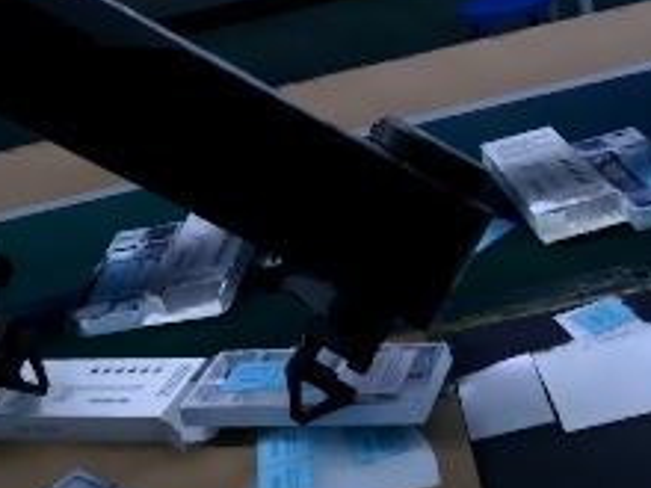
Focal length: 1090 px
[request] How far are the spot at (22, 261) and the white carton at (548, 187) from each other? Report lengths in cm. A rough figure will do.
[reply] approximately 78 cm
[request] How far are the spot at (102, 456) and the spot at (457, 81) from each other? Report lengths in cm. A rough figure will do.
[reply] approximately 106 cm
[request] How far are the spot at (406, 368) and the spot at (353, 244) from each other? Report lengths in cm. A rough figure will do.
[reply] approximately 41 cm
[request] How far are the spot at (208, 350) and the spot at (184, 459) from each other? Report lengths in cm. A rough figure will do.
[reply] approximately 21 cm
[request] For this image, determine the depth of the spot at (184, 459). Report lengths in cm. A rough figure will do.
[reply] approximately 107 cm
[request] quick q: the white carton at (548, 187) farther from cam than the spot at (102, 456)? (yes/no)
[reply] yes
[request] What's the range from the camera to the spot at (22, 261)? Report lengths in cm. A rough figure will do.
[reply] approximately 163 cm
